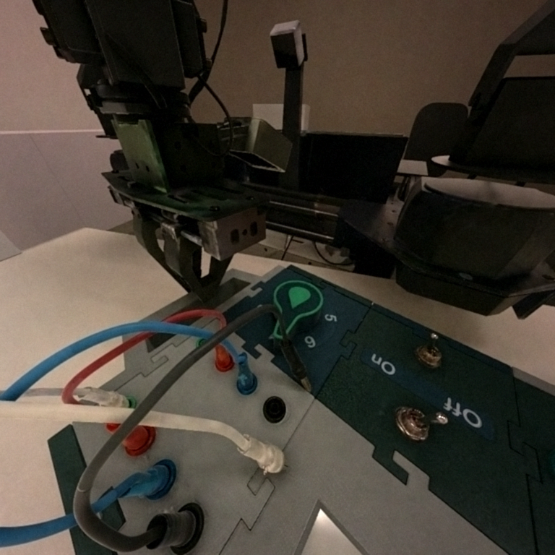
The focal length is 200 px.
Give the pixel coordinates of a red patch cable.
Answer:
(76, 381)

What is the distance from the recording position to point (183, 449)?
104mm

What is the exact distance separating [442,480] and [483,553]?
0.069ft

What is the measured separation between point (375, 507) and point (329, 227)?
464mm

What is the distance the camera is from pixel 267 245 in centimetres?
58.5

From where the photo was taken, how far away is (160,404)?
0.12 meters

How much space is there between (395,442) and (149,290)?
1.145 feet

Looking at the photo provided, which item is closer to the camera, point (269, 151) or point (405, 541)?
point (405, 541)

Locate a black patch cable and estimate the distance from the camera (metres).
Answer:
(89,521), 0.047 metres

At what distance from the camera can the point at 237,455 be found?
0.10 meters

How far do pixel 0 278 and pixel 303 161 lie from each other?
57.8 cm

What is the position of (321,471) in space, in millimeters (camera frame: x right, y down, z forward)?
(22, 96, 98)

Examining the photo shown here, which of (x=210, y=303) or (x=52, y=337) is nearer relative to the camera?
(x=210, y=303)

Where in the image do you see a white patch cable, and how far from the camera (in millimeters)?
[105, 415], 43 millimeters

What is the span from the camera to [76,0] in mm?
68

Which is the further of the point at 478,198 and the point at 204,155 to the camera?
the point at 478,198

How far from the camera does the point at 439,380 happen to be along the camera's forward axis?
0.441ft

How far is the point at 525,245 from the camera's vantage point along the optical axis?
16.6 cm

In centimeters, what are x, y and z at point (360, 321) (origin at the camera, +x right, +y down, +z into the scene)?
(7.3, 3.8, 17.4)

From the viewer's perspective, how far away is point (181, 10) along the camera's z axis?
0.08 meters

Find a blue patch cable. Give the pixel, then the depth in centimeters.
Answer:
(37, 369), 4.6 centimeters
